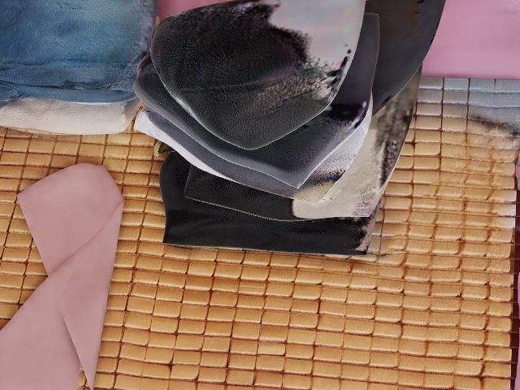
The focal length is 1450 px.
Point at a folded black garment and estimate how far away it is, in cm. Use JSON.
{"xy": [252, 80], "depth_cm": 179.4}
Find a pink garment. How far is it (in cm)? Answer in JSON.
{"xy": [48, 356], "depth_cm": 189.1}
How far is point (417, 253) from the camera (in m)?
1.955
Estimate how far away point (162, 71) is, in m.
1.829
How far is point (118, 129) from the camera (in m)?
2.039
